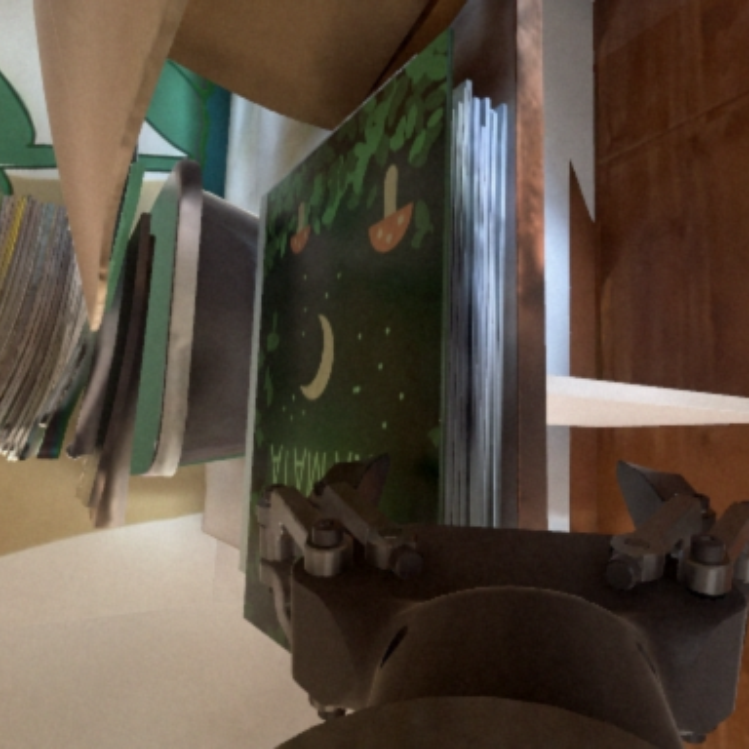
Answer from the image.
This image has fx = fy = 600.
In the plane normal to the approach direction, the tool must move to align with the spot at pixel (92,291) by 18.7 cm left and 6.5 cm up.
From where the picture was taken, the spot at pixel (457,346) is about 27.1 cm away.
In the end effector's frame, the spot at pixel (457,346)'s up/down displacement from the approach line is 4.1 cm up.
